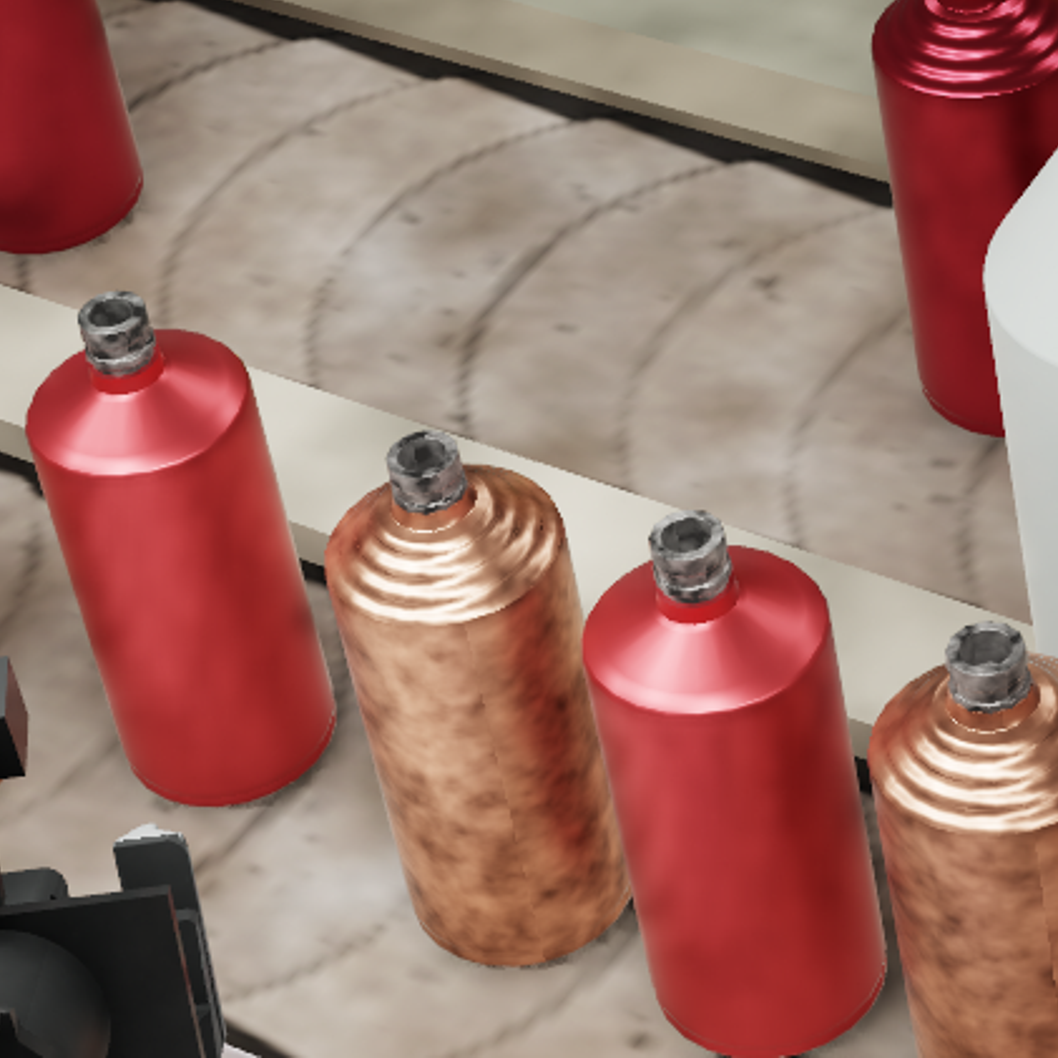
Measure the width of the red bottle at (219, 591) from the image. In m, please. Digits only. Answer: 0.08
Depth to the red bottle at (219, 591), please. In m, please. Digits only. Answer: 1.63
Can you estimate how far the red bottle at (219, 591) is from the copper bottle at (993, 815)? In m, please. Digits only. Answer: 0.34
